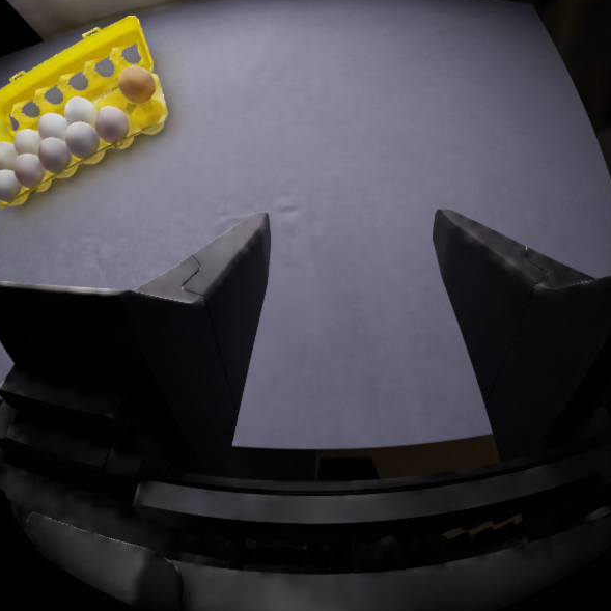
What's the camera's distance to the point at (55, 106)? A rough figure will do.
Somewhere near 41cm.
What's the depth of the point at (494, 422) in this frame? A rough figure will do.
It's 8cm away.
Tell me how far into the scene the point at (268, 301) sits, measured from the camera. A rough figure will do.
It's about 36cm away.
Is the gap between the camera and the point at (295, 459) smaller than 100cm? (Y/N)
Y
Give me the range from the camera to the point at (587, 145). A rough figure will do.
36cm, roughly.
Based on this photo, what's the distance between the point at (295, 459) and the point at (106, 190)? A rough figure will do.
It comes to 68cm.
